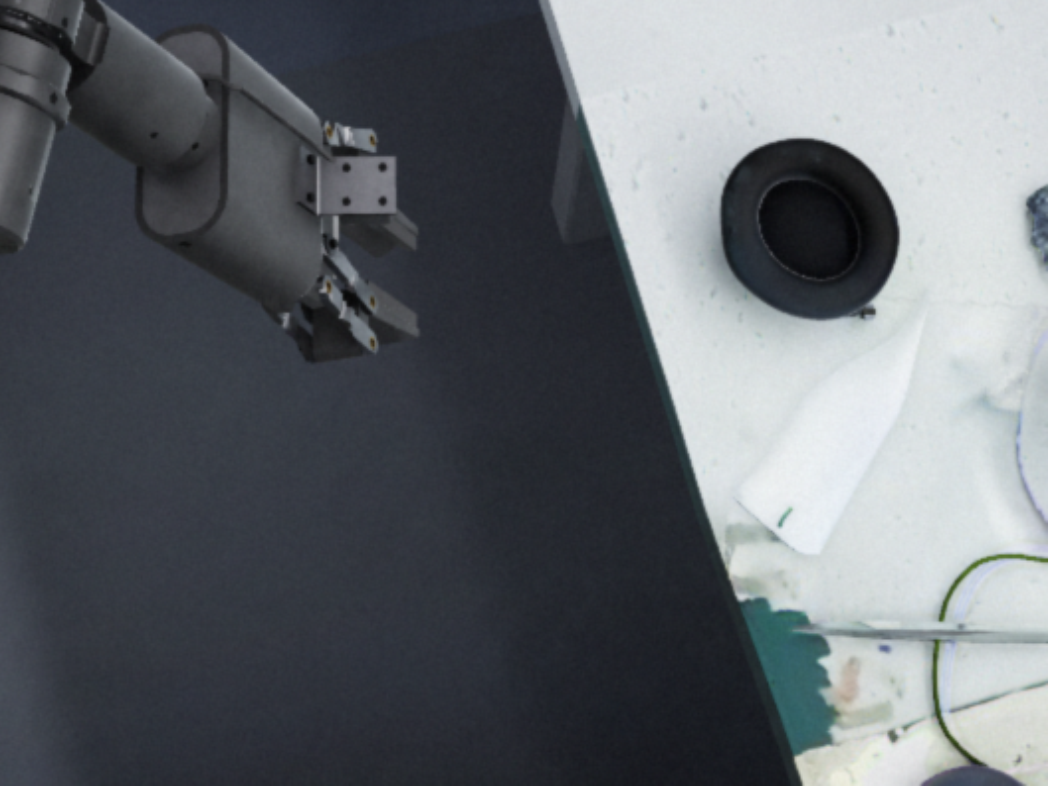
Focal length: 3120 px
Estimate the actual length of the white flat tapered slab located at (797, 480).
a: 15 centimeters b: 130 centimeters c: 63 centimeters d: 31 centimeters
Answer: a: 15 centimeters
Before I do anything, I need to know how wide the black ear cushion located at (825, 266) is.
a: 5 centimeters b: 2 centimeters c: 9 centimeters d: 1 centimeter
Answer: c: 9 centimeters
For my lab report, what is the width of the white flat tapered slab located at (797, 480)?
a: 2 centimeters b: 4 centimeters c: 3 centimeters
Answer: b: 4 centimeters
If you stretched a string from the grey metal tweezers located at (880, 630) straight to the white flat tapered slab located at (797, 480), how long would it be?
a: 14 centimeters b: 23 centimeters c: 9 centimeters d: 37 centimeters
Answer: c: 9 centimeters
